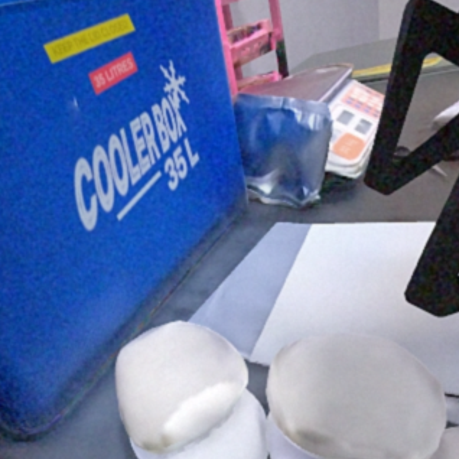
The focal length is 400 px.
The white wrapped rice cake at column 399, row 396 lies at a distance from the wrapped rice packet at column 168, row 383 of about fourteen centimetres.
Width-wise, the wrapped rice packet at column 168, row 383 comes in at nine centimetres.
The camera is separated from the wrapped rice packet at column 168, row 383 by twenty-six centimetres.
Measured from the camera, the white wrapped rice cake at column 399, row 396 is twenty-one centimetres away.
